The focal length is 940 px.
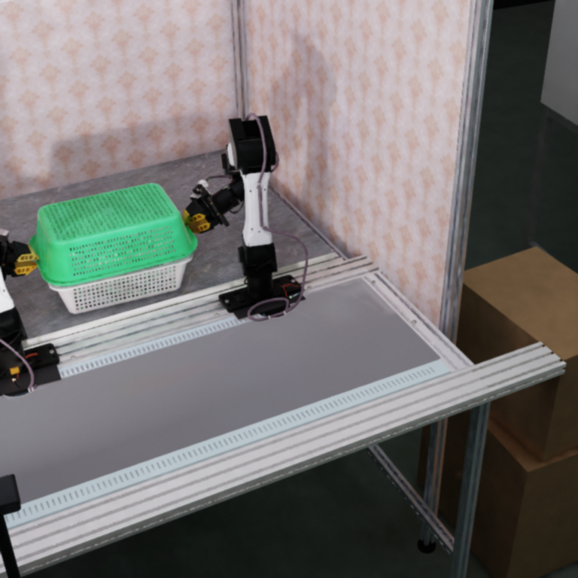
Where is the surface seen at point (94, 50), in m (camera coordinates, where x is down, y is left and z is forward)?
(-0.671, 0.546, 2.637)

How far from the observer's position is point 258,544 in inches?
104.74

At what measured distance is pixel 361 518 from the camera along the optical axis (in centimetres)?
273.2

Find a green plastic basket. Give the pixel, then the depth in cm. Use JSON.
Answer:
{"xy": [55, 238], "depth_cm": 214.2}

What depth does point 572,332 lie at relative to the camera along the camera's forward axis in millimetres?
2182

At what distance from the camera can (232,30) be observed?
9.112 ft

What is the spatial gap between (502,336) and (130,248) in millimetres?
913

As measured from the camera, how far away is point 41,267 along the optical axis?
2223 mm

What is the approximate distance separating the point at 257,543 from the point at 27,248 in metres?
1.071

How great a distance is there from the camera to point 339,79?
91.98 inches

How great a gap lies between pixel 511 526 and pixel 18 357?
1286 mm

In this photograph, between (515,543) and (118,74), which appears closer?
(515,543)

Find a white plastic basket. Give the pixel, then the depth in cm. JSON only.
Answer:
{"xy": [70, 290], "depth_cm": 218.5}

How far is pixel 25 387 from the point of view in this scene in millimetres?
2034

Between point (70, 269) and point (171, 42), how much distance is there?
89.5 cm

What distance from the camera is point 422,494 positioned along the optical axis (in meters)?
2.807

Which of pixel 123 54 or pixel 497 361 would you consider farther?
pixel 123 54

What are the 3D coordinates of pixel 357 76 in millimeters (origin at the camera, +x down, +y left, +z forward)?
(-509, -165, 2250)

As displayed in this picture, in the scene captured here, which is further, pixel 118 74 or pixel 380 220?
pixel 118 74
